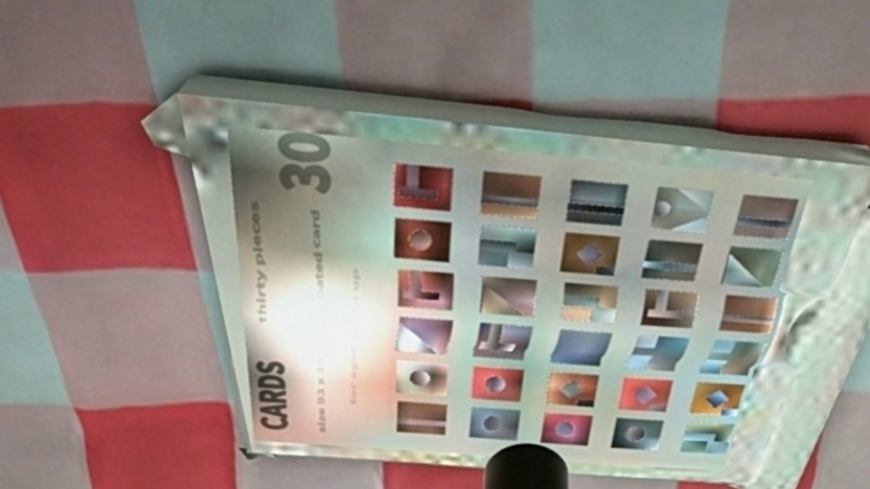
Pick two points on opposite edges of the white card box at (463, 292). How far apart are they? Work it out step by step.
Physical size ≈ 15.5 cm
Edges: (213, 266), (864, 334)
Apparent size = √((864 − 213)² + (334 − 266)²) = 655 px
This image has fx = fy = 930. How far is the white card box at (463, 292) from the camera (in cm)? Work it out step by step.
Depth = focal length × physical size / apparent size = 930 × 15.5 / 655 = 22.0 cm
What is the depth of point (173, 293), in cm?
22.9
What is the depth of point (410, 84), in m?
0.200
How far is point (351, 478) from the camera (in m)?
0.264
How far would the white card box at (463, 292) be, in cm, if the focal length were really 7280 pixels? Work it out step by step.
Depth = focal length × physical size / apparent size = 7280 × 15.5 / 655 = 172.3 cm
